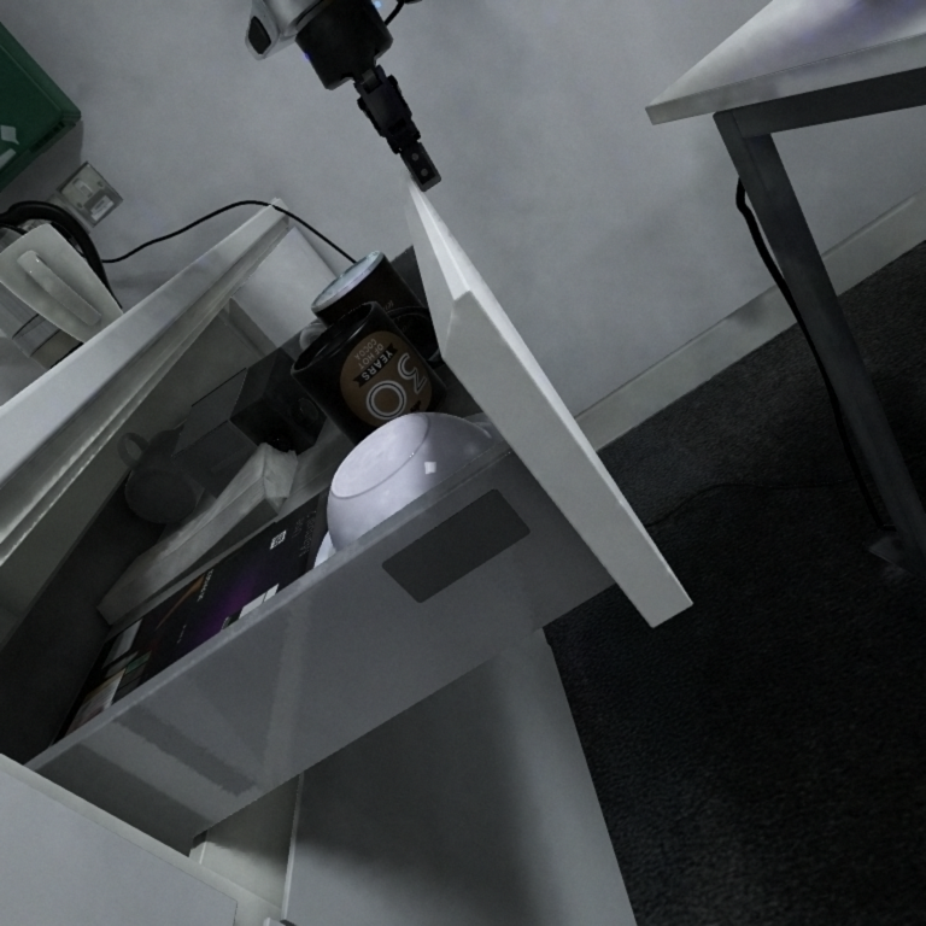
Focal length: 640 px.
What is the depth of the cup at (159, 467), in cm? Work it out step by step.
Physical size ≈ 10.5 cm
Edge pixels: (154, 435), (169, 523)
Apparent size = √((169 − 154)² + (523 − 435)²) = 89 px
Distance from the camera = focal length × physical size ÷ apparent size = 640 × 10.5 ÷ 89 = 75.5 cm
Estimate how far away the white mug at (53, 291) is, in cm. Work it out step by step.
Physical size ≈ 6.6 cm
Edge pixels: (35, 310), (84, 261)
Apparent size = √((84 − 35)² + (310 − 261)²) = 69 px
Distance from the camera = focal length × physical size ÷ apparent size = 640 × 6.6 ÷ 69 = 61.2 cm
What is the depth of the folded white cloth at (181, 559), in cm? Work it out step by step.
Physical size ≈ 23.1 cm
Edge pixels: (111, 624), (296, 455)
Apparent size = √((296 − 111)² + (624 − 455)²) = 251 px
Distance from the camera = focal length × physical size ÷ apparent size = 640 × 23.1 ÷ 251 = 58.9 cm
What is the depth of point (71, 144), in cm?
118.2
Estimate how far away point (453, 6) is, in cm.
114.5
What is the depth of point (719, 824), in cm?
83.5
